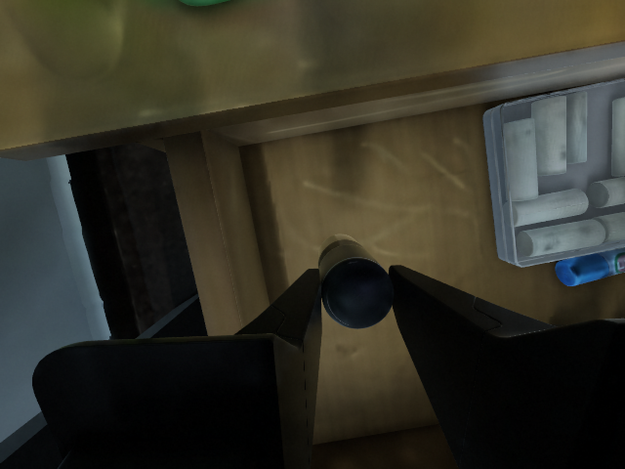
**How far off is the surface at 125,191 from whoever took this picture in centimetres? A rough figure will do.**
70

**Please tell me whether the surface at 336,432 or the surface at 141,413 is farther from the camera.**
surface at 336,432

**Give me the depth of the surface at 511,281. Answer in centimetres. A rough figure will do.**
22

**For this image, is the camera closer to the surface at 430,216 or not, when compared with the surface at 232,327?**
No.

